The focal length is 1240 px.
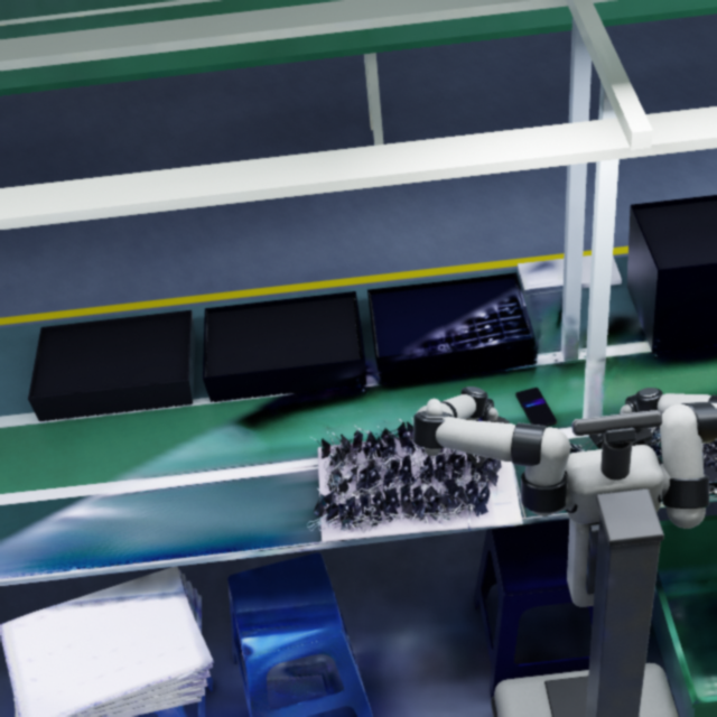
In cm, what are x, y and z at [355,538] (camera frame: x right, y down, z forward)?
(-0.7, 45.0, 311.0)

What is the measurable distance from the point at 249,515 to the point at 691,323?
1338 millimetres

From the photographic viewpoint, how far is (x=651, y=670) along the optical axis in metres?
3.40

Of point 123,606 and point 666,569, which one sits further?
point 666,569

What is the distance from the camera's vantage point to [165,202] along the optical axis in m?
2.45

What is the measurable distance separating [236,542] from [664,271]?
4.400 feet

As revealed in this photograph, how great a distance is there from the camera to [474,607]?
3835mm

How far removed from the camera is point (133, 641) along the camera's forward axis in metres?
3.12

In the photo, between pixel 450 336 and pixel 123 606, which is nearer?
pixel 123 606

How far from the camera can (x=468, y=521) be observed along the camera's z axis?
3089mm

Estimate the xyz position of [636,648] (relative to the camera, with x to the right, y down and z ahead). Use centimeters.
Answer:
(60.7, 63.1, 271.1)

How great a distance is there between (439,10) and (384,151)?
0.60m

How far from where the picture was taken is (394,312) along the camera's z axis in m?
3.63

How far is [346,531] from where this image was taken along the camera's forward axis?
122.97 inches

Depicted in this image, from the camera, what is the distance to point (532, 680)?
3.42 m

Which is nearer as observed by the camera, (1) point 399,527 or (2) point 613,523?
(2) point 613,523

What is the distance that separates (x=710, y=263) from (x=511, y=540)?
924 mm
